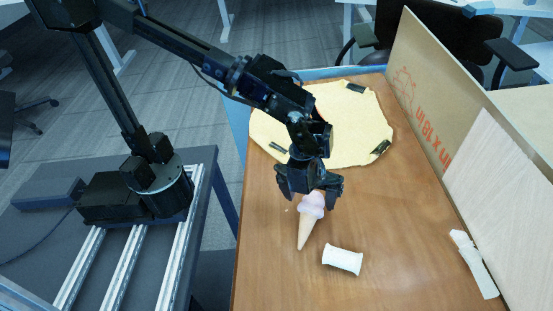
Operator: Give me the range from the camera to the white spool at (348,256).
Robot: Approximately 0.406 m.
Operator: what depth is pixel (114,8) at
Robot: 0.311 m.
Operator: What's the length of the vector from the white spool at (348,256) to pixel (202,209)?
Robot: Estimated: 0.321 m.
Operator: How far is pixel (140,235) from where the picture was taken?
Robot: 0.565 m, roughly.
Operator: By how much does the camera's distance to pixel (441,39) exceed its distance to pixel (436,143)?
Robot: Pixel (441,39) is farther by 0.719 m.
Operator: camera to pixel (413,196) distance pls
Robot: 0.492 m, roughly.
